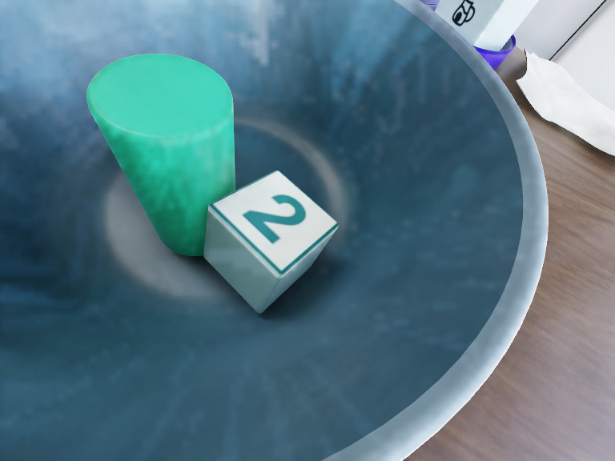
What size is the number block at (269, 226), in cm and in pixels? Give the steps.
Real size ≈ 4.0 cm
Edges: (220, 273), (304, 193)
Size in pixels = √((304 − 220)² + (273 − 193)²) = 116 px
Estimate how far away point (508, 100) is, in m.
0.082
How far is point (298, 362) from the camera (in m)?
0.064
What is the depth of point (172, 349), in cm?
7.9
